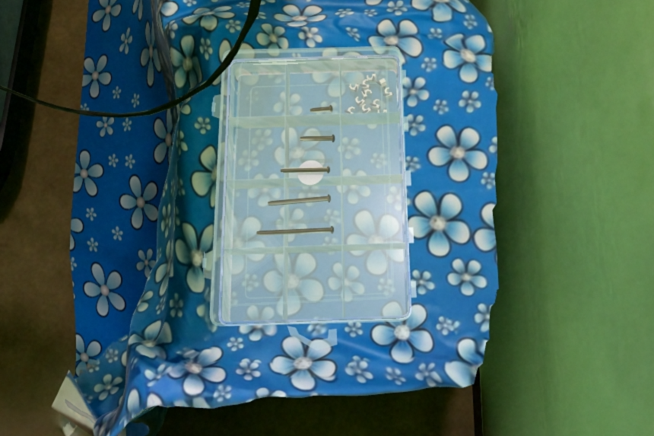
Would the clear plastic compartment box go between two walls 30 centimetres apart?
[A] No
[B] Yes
B
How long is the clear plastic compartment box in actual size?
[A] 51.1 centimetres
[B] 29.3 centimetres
B
